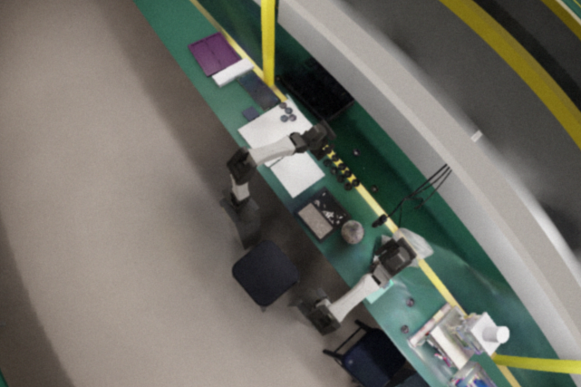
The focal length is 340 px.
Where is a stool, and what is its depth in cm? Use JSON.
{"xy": [264, 281], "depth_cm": 174.3}
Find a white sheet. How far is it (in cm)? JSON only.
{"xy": [295, 165], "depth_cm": 168.7}
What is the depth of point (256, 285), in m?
1.73
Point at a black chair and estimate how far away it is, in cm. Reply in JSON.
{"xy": [380, 362], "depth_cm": 161.6}
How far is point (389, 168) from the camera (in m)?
1.74
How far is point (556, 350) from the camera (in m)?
0.96
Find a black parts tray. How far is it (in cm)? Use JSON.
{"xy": [328, 199], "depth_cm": 163.2}
